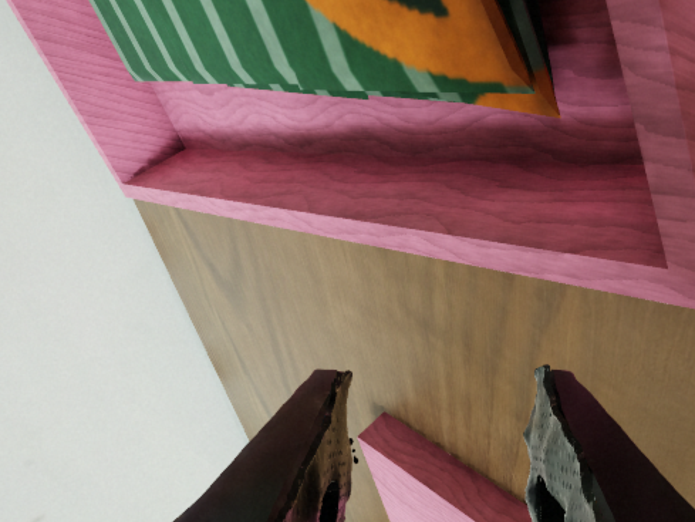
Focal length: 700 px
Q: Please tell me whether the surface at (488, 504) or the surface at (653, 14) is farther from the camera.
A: surface at (488, 504)
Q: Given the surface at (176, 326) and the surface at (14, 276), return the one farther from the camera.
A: surface at (176, 326)
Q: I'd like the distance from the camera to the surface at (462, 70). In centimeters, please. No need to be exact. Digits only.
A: 14
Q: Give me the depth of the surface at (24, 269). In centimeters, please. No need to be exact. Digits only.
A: 47
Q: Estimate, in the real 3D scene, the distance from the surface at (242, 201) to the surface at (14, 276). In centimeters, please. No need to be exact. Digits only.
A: 28
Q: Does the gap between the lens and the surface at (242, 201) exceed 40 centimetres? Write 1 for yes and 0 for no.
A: 0
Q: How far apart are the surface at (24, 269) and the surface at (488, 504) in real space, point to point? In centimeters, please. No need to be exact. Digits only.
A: 33
